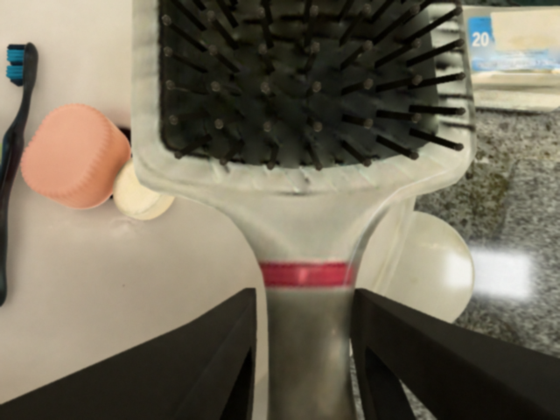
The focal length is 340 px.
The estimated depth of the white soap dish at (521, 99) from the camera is 25 centimeters.
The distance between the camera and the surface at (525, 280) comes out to 25 centimeters.
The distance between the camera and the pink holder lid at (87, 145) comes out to 21 centimeters.
